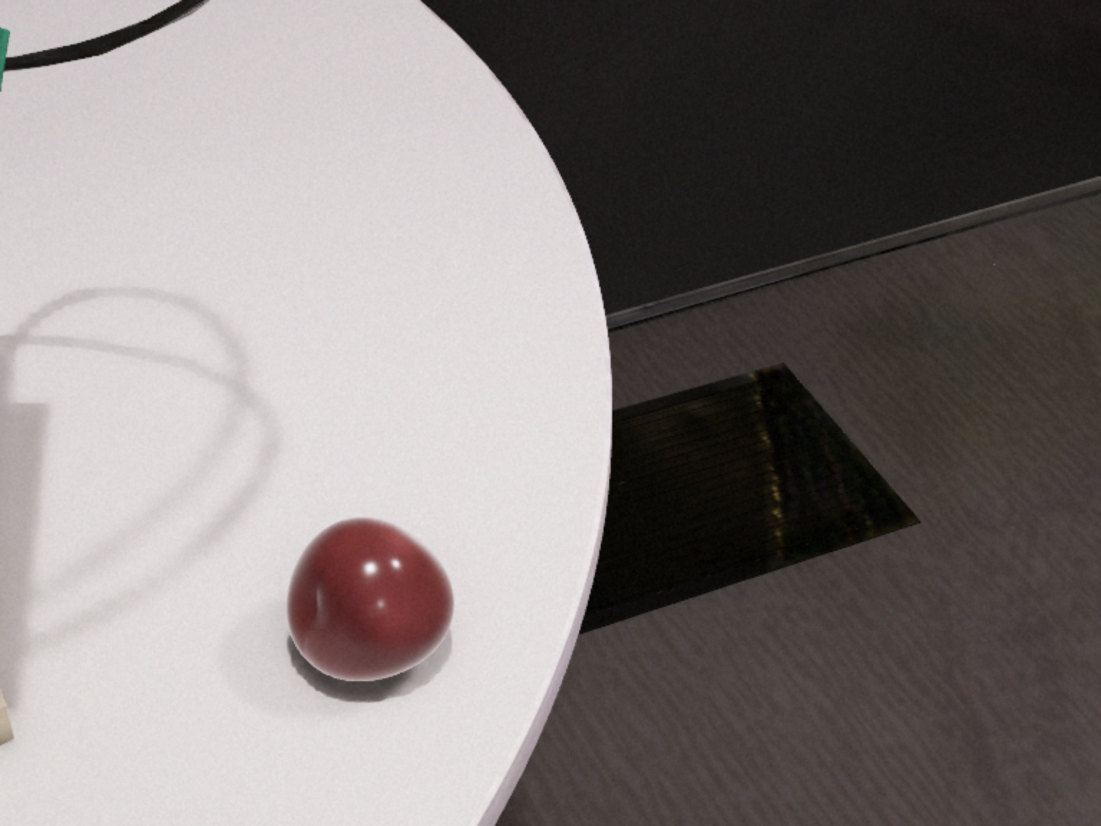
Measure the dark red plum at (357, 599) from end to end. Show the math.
Actual size ≈ 5.4 cm
Edge pixels: (286, 599), (454, 599)
Size in pixels = 454 − 286 = 168 px
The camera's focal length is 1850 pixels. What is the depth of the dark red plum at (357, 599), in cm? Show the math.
Distance from the camera = focal length × actual size / size in pixels = 1850 × 5.4 / 168 = 59.5 cm
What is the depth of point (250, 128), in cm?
84.6
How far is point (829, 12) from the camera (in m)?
1.798
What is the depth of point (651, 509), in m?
1.747
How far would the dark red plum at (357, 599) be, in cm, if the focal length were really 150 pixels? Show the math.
Distance from the camera = focal length × actual size / size in pixels = 150 × 5.4 / 168 = 4.8 cm
